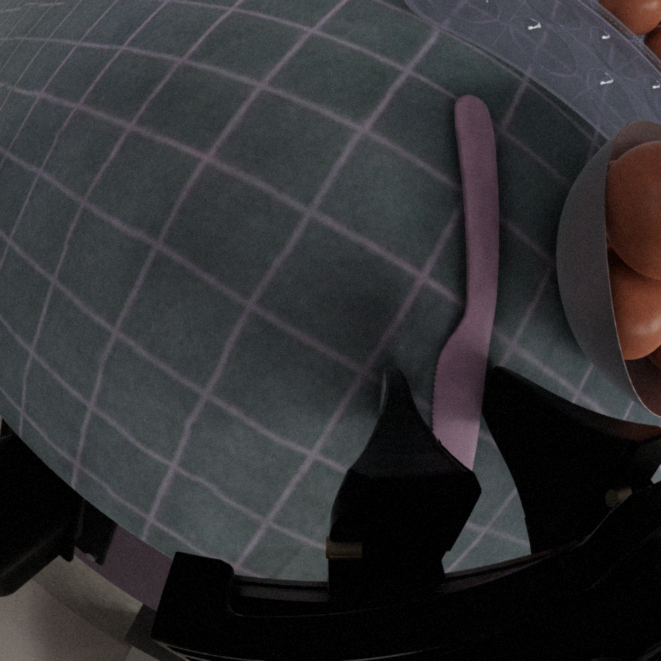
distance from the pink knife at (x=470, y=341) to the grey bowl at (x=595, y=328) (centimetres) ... 4.7
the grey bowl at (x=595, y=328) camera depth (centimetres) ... 8.2
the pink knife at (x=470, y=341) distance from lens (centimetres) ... 11.5
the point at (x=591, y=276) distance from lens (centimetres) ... 7.8
